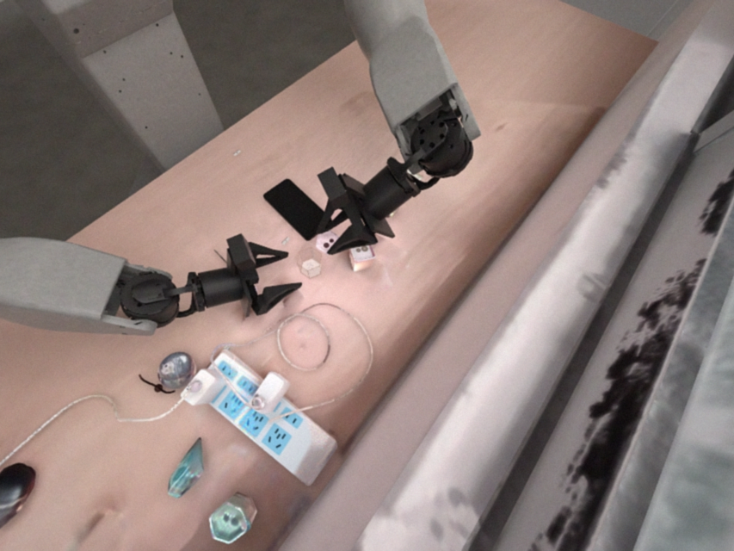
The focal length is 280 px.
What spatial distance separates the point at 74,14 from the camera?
339 mm

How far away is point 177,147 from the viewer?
2.026ft

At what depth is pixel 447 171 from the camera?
378 mm

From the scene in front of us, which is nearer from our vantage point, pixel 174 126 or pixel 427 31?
pixel 427 31

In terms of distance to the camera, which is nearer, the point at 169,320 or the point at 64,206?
the point at 169,320

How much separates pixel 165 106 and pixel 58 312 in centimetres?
47.5

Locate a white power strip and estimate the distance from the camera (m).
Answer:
(301, 440), 0.403 m

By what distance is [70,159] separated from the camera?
1.418 m

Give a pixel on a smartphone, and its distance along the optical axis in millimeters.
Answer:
[297, 213], 566 millimeters

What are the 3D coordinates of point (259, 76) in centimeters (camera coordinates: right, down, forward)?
(-72.8, -132.1, 180.4)

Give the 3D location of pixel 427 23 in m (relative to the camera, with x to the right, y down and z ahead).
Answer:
(0.069, -0.305, 0.351)

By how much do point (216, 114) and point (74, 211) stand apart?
52.27 inches

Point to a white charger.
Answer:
[268,399]

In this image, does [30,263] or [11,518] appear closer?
[30,263]

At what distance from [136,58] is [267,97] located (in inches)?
58.92

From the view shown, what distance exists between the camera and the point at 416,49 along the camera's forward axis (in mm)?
352

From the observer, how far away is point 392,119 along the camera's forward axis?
37.2 centimetres

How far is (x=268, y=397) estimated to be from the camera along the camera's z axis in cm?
36.8

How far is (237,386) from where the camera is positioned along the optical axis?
418 millimetres

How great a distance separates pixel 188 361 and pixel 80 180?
1718mm
